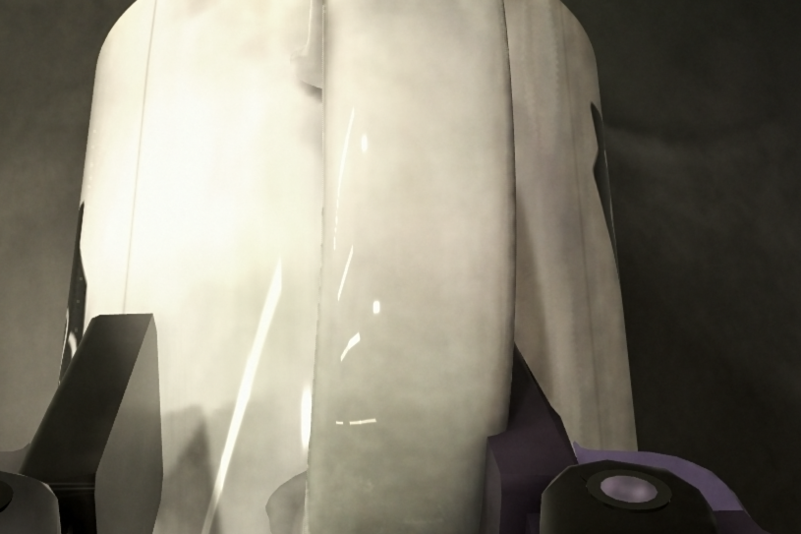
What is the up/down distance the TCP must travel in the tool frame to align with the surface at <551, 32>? 35 millimetres up
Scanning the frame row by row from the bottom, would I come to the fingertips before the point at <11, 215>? Yes
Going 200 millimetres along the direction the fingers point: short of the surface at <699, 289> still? No
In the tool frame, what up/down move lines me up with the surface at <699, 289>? 21 millimetres down
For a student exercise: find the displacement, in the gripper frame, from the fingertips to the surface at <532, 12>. 33 millimetres right / 38 millimetres up / 50 millimetres forward
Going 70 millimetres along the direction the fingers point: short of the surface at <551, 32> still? No
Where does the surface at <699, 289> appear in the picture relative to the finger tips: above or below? Above
